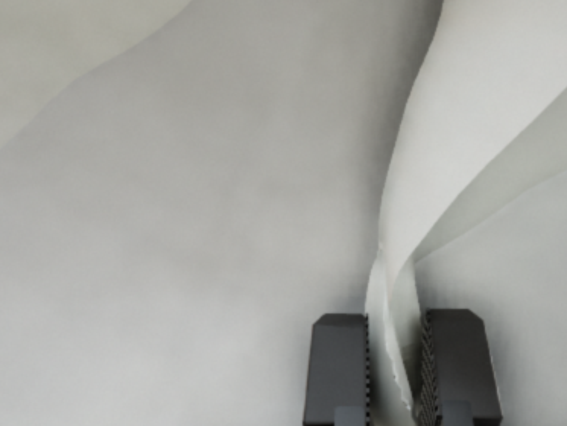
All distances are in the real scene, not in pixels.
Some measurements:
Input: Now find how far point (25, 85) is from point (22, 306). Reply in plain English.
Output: Just about 1.6 inches.
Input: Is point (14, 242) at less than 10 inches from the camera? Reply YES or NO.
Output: YES.
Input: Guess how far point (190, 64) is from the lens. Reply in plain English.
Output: It's roughly 4.3 inches from the lens.
